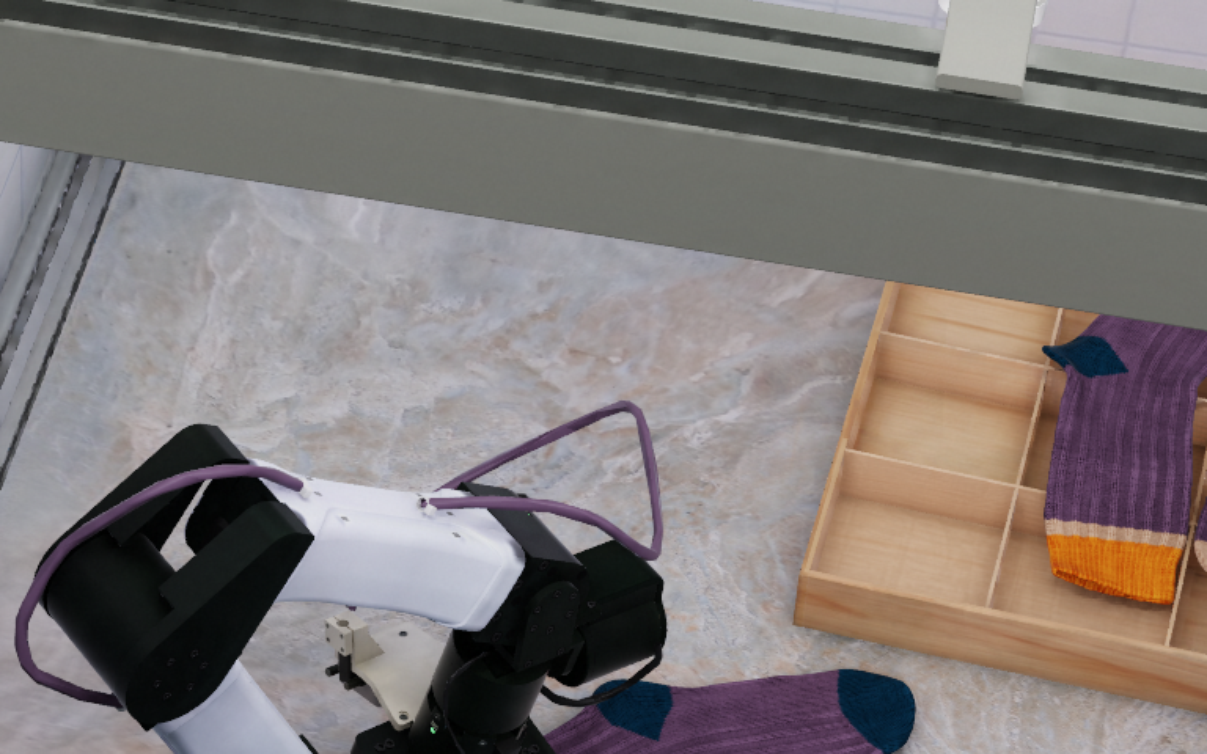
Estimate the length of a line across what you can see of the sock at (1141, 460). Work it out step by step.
Actual span ~ 8.5 cm
Endpoints: (1053, 450), (1192, 466)
Apparent span = sqrt((1192 - 1053)**2 + (466 - 450)**2) = 140 px
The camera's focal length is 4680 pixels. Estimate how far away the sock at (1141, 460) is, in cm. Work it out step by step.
Depth = focal length * actual span / apparent span = 4680 * 8.5 / 140 = 284.1 cm
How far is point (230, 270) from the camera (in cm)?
303.3
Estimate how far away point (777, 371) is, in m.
3.00
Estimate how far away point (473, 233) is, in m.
3.07
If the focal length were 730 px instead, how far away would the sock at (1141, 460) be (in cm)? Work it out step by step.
Depth = focal length * actual span / apparent span = 730 * 8.5 / 140 = 44.3 cm
